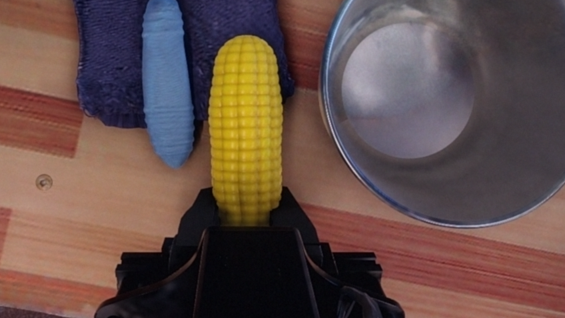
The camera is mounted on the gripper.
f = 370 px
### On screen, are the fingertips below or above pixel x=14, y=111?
below

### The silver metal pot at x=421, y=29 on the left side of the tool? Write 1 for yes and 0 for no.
0

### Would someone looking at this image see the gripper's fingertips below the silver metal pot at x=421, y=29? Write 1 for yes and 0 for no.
1

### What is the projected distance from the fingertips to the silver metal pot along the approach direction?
43 millimetres

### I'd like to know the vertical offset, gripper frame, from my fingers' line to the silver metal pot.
up: 82 millimetres

